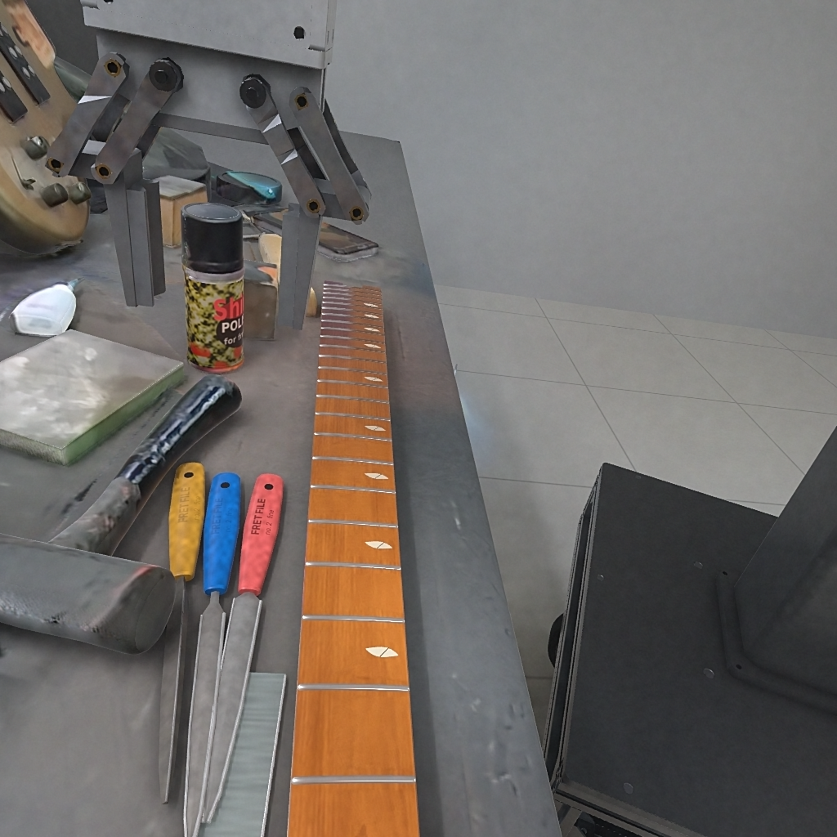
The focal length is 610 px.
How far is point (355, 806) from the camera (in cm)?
20.2
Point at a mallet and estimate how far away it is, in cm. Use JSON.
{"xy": [122, 593], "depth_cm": 24.2}
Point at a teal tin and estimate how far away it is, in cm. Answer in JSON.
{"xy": [252, 189], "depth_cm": 83.1}
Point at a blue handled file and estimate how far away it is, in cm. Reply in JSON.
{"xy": [223, 492], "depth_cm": 34.5}
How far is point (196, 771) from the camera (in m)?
0.22
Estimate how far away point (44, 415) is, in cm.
36.6
